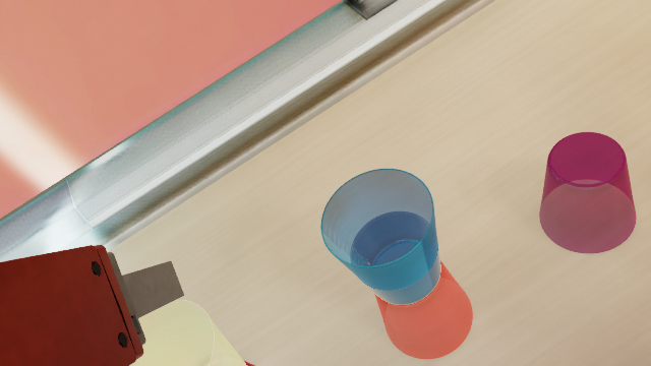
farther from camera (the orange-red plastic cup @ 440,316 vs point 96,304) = orange-red plastic cup @ 440,316
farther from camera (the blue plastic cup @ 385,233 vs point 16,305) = blue plastic cup @ 385,233
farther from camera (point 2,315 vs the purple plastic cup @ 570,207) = purple plastic cup @ 570,207
